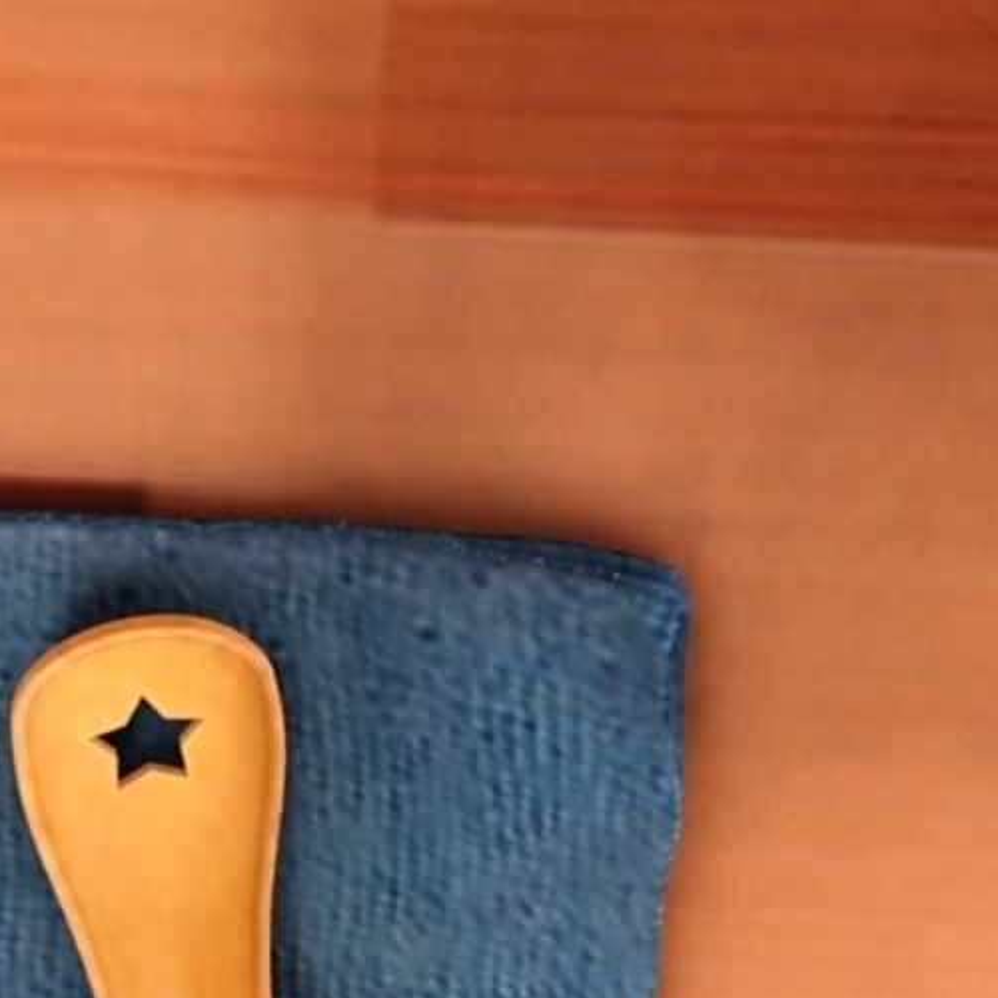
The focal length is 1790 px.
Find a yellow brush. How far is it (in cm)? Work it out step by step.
Location: (188, 877)
Edge pixels: (32, 833), (276, 833)
Apparent span = 276 - 32 = 244 px
True span ~ 2.6 cm
Depth = focal length * true span / apparent span = 1790 * 2.6 / 244 = 19.1 cm
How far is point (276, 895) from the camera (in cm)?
19.4
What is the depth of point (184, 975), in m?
0.19
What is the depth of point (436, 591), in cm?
18.7
